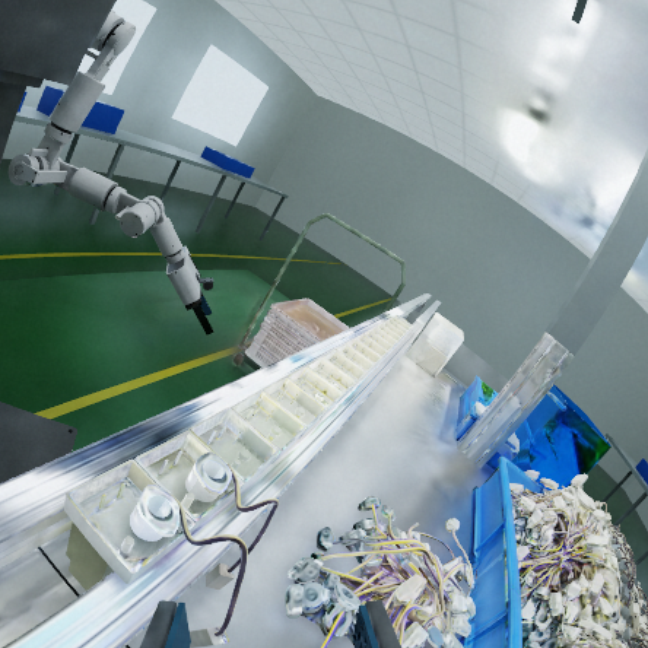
depth of the aluminium post at (492, 423): 31.5 in
depth of pixel (561, 613): 13.8 in
depth of pixel (317, 362): 18.4 in
depth of pixel (129, 623): 4.8 in
depth of pixel (13, 172): 22.3 in
depth of pixel (231, 485): 9.0 in
